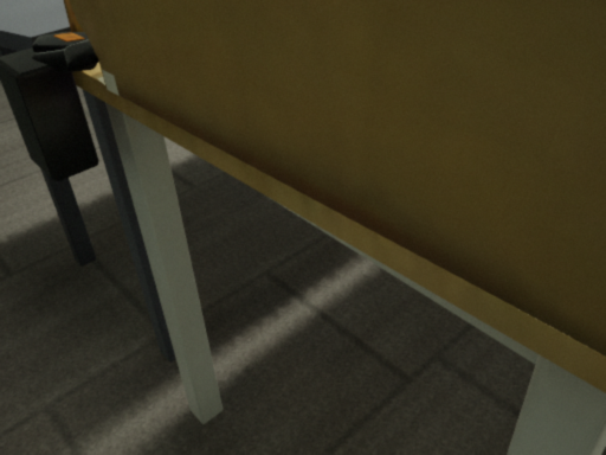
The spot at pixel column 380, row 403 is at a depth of 1145 mm.
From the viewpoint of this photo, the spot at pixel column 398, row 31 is 290 mm away.
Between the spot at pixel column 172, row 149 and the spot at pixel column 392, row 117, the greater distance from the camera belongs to the spot at pixel column 172, row 149.
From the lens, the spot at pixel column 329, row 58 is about 334 mm away.
